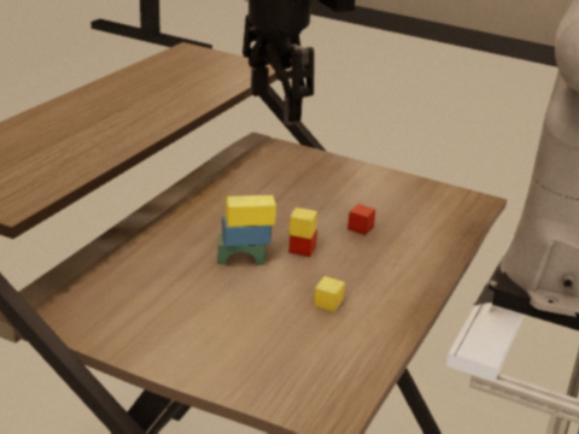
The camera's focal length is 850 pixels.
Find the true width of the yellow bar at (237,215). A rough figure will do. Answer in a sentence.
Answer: To fit around the yellow bar at (237,215), the fingers should spread 4 cm.
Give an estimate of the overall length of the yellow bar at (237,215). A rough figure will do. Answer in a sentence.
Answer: The true length of the yellow bar at (237,215), not its pixel size, is 6 cm.
